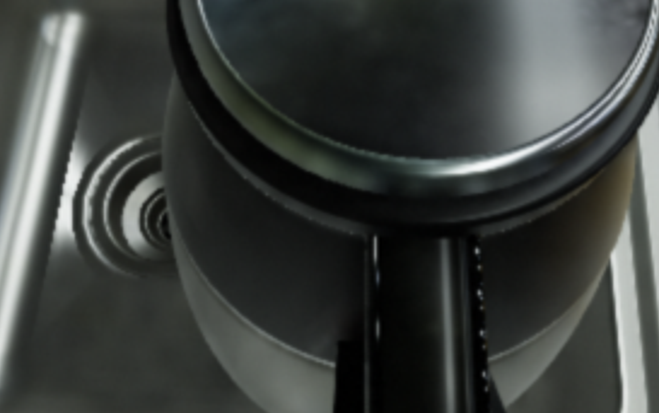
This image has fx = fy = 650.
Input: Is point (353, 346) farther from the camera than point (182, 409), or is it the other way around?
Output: point (182, 409)
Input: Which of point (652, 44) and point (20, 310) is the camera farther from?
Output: point (20, 310)
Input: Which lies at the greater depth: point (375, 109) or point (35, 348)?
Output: point (35, 348)
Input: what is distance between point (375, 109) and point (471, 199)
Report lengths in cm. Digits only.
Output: 2.0
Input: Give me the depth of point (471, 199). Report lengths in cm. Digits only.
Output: 9.4
